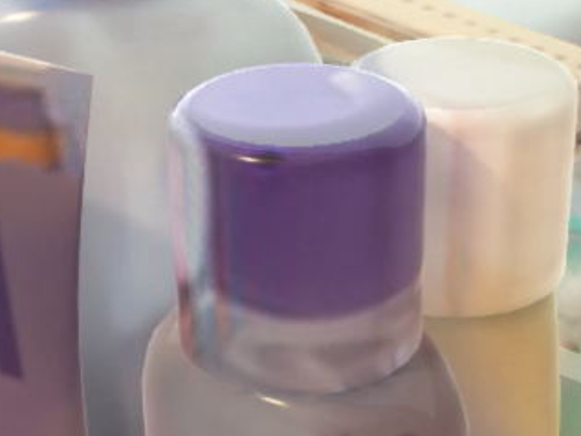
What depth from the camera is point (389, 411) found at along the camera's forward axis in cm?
20.9

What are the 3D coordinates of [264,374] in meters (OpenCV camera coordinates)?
(-0.003, 0.021, 0.208)

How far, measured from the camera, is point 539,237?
0.238m

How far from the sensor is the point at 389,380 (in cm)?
21.2

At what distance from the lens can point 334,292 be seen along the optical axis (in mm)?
202

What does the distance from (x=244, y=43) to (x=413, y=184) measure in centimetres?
6.7

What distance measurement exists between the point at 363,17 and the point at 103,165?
98 mm

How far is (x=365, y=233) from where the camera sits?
201 mm

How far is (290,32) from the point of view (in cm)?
26.9

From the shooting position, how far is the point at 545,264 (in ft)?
0.793

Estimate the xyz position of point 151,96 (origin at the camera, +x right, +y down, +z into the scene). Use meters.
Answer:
(-0.023, -0.020, 0.259)

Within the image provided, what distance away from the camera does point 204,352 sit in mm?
212

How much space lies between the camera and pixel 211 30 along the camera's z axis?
26.0 centimetres

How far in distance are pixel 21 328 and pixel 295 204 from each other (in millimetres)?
55

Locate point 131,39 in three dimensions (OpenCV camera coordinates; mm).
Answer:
(-26, -29, 257)

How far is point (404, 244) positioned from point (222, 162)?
0.089ft

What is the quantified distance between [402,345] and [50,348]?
0.053 m
